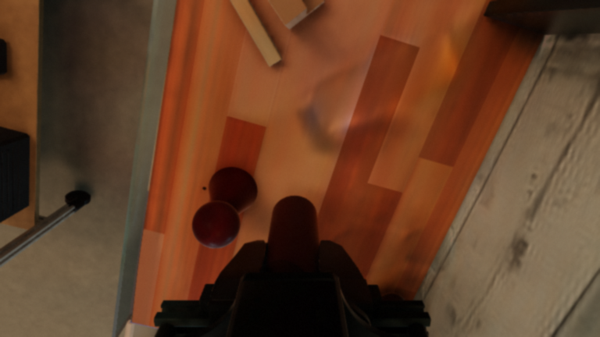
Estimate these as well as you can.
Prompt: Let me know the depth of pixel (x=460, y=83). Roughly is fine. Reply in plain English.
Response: Seen from the camera, pixel (x=460, y=83) lies at a depth of 24 centimeters.

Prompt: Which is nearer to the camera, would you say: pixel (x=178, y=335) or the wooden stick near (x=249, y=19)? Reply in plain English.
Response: Comparing how far pixel (x=178, y=335) and the wooden stick near (x=249, y=19) are from the camera, the nearer is pixel (x=178, y=335).

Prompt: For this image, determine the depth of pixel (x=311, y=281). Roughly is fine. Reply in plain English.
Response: Relative to the camera, pixel (x=311, y=281) sits at a depth of 9 centimeters.

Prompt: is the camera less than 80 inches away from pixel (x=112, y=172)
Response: yep

